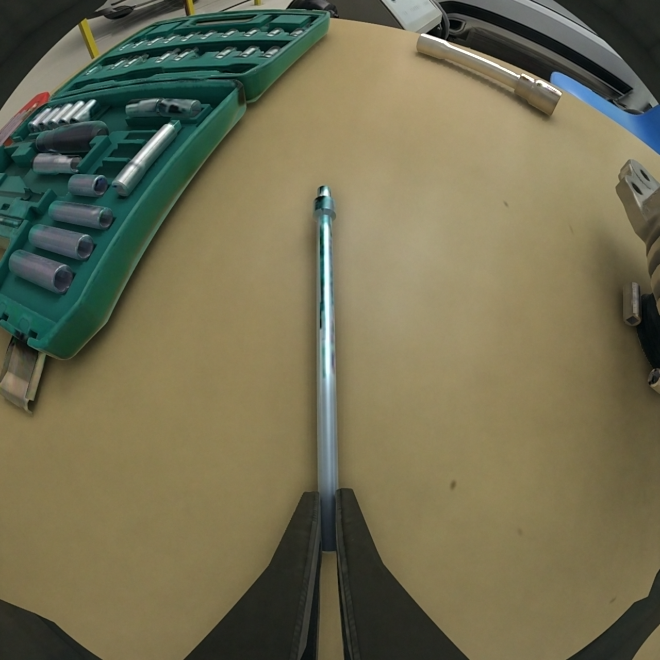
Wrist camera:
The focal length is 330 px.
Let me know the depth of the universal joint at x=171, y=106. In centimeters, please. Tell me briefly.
Estimated at 15.4 cm.

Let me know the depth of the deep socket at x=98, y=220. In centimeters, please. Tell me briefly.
Estimated at 12.4 cm.

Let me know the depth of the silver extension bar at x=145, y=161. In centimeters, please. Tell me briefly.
Estimated at 13.9 cm.

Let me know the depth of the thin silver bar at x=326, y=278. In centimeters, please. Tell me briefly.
Estimated at 12.1 cm.

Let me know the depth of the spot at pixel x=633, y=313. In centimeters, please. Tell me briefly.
Estimated at 13.0 cm.

